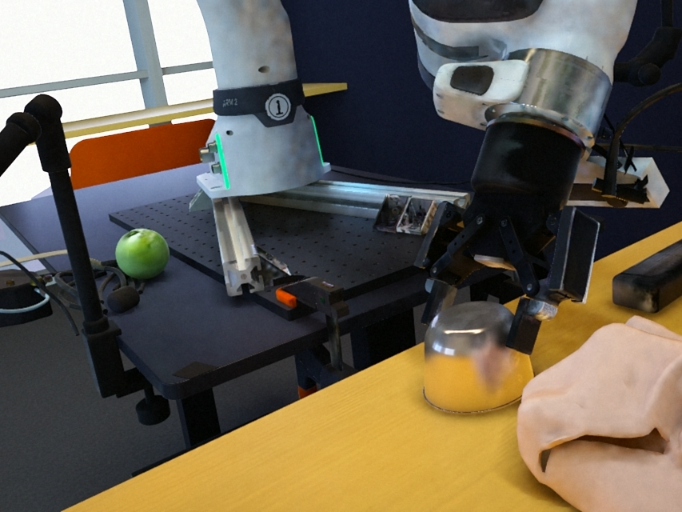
1. Between the long black box at (671, 282) and the round green vegetable at (140, 252), which is further from where the shot was taken?
the round green vegetable
2. Tell me the distance from the viewpoint to the surface at (309, 404).
52 centimeters
3. I need to know: is the surface at (585, 247) over 30 centimeters from the camera?
yes
4. Tell me how far into the scene the surface at (301, 122) sits, measured from the camera.
92 centimeters
5. how far away is the surface at (404, 353) from the camera in this shot
58 centimeters
